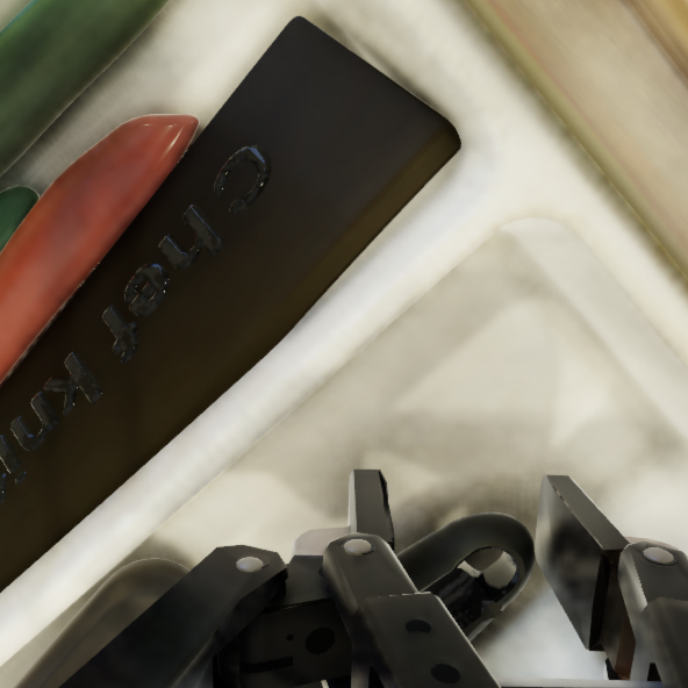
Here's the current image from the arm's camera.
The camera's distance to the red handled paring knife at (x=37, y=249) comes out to 0.148m.
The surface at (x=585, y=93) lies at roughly 0.094m from the camera.
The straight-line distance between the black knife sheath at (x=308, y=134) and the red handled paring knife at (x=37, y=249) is 0.063m.
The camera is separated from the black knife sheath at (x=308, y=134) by 0.136m.
